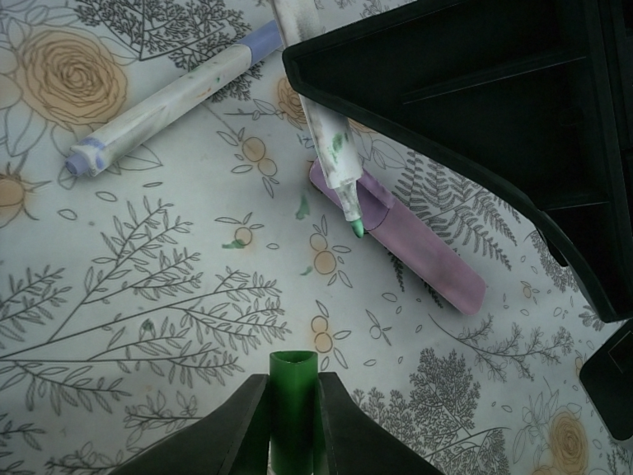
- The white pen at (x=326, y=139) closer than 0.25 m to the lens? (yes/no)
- Yes
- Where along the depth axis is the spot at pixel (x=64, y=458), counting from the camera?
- Roughly 0.173 m
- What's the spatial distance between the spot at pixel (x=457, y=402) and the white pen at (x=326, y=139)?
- Roughly 0.174 m
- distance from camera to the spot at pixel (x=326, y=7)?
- Roughly 0.301 m
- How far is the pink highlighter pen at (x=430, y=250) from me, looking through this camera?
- Roughly 0.277 m
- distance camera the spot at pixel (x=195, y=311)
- Roughly 0.211 m
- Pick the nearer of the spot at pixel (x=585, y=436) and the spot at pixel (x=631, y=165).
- The spot at pixel (x=631, y=165)
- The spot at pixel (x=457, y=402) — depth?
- Roughly 0.282 m
